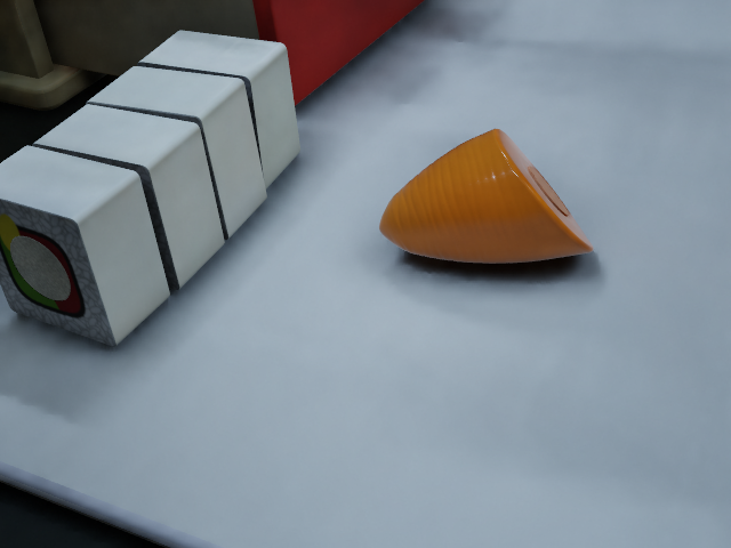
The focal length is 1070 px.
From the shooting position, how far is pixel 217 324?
0.261 meters

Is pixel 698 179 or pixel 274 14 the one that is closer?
pixel 698 179

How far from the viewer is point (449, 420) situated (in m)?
0.227

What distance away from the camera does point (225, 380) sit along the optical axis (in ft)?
0.801

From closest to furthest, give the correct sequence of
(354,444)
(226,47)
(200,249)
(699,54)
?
(354,444)
(200,249)
(226,47)
(699,54)

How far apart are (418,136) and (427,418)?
11.9 cm

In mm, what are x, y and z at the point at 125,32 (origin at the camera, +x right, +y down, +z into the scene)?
(-79, -80, 354)

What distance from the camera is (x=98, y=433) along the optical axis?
0.235 metres

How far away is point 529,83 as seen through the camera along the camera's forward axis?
1.122ft

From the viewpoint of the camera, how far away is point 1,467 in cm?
23.0

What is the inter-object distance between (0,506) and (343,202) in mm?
121

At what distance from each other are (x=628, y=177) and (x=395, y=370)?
96 mm

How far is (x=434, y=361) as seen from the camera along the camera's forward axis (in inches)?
9.53

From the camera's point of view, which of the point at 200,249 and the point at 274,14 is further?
the point at 274,14

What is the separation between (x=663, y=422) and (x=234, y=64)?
14.7 centimetres

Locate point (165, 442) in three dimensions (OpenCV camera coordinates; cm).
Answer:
(-4.3, 3.6, 23.0)

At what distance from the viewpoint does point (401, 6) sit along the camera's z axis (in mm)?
378
